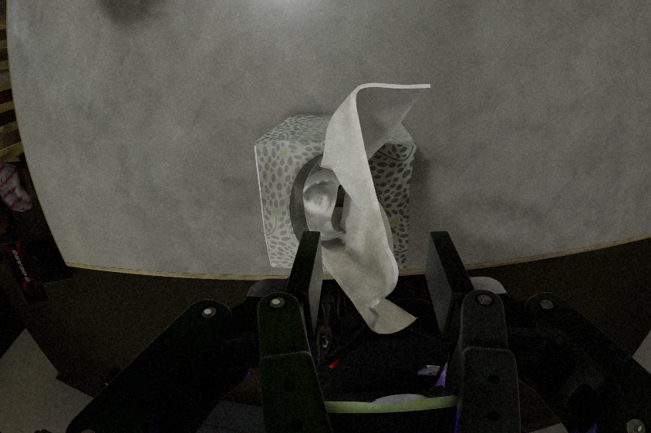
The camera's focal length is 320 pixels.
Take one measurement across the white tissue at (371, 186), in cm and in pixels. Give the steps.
Real size ≈ 9.5 cm
Edge pixels: (364, 319), (377, 83)
Size in pixels = √((377 - 364)² + (319 - 83)²) = 236 px
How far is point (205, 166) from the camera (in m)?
0.35
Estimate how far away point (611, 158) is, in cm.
34.6
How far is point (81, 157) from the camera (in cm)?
34.4
